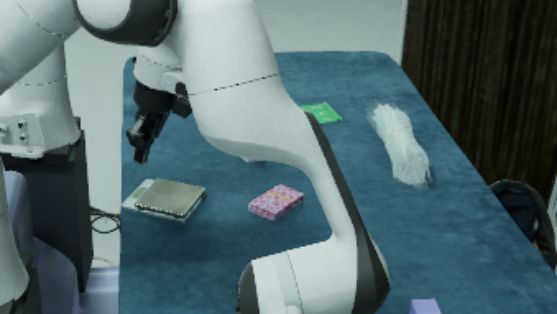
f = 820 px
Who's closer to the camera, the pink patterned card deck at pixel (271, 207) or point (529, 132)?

Of the two, the pink patterned card deck at pixel (271, 207) and point (529, 132), the one nearest the camera is the pink patterned card deck at pixel (271, 207).

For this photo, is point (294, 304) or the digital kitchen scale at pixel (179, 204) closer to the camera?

Looking at point (294, 304) and the digital kitchen scale at pixel (179, 204), the camera sits closer to point (294, 304).

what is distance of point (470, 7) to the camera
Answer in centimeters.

The camera depth at point (470, 7) is 223 cm.

